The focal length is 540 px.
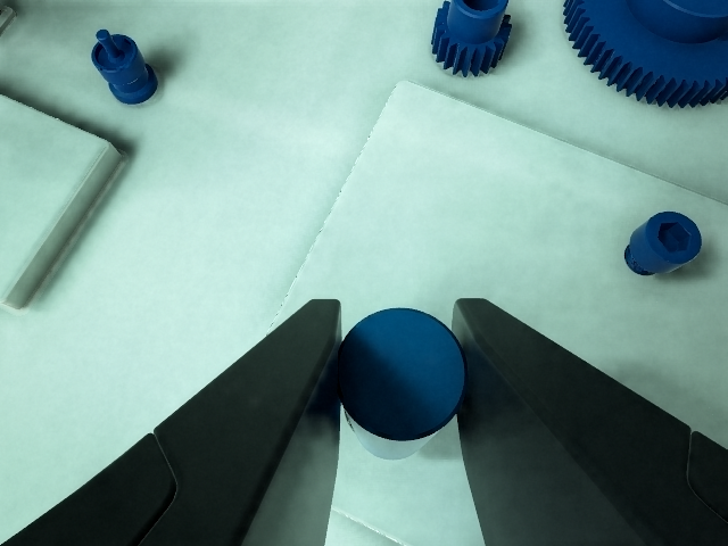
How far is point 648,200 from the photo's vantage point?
5.34 inches

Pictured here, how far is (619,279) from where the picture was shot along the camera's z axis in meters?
0.130

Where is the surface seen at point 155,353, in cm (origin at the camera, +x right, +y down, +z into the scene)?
(-5.3, 2.1, 13.8)

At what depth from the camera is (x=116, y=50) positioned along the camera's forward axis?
0.478ft

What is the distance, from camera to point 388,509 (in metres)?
0.114

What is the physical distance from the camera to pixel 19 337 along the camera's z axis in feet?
0.455

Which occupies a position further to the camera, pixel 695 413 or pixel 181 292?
pixel 181 292

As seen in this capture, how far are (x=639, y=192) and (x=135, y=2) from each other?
16.0cm

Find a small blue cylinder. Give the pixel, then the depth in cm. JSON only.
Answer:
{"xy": [124, 54], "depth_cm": 14.9}

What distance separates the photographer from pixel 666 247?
0.122 meters

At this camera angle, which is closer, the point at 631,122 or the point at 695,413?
the point at 695,413

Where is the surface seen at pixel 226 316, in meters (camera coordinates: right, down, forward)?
(-0.036, 0.011, 0.141)

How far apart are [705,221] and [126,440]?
15.3cm

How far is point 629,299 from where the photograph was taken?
128mm

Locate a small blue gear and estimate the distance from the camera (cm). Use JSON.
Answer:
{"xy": [463, 25], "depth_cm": 14.8}

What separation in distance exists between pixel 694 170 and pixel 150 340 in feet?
0.515

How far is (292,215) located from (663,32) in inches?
4.62

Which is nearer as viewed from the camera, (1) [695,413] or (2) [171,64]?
(1) [695,413]

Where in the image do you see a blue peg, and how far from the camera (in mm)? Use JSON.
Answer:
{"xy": [396, 404], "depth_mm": 62}

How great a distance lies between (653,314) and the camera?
0.127 m
